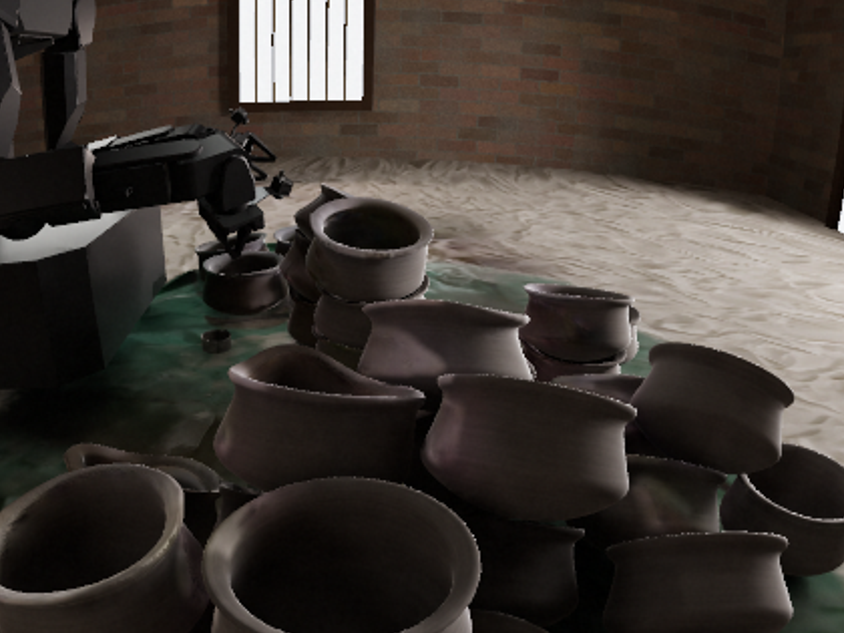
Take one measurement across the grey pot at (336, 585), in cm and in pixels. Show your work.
Real size ≈ 14.9 cm
Edge pixels: (213, 604), (468, 604)
Apparent size = 468 − 213 = 255 px
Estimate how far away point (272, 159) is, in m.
1.35
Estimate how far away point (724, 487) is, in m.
0.86
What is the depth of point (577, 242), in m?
2.10
